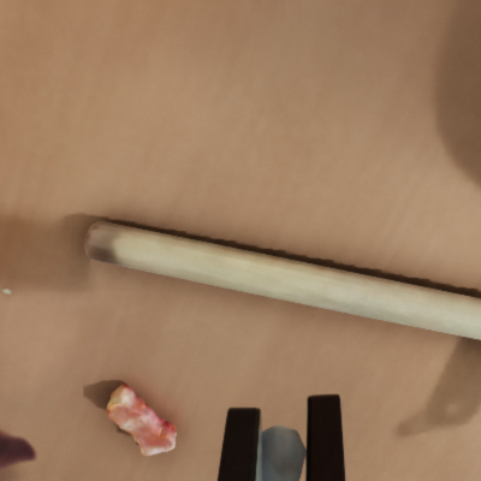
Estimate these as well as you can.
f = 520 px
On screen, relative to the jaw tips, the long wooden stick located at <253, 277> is higher.
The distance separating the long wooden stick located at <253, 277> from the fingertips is 5.2cm.
